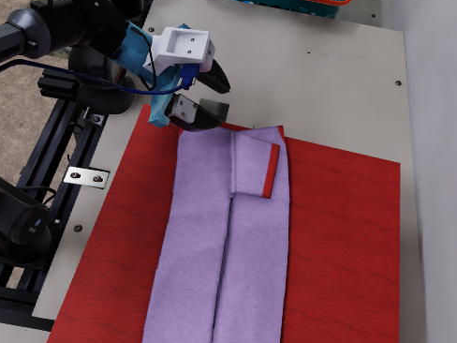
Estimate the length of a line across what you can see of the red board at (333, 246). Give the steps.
Real size: about 17.0 cm
Opposite edges: (288, 245), (399, 248)
Apparent size = sqrt((399 - 288)^2 + (248 - 245)^2) = 111 px
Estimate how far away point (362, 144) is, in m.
0.965
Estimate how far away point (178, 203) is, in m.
0.726
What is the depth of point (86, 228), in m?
0.807
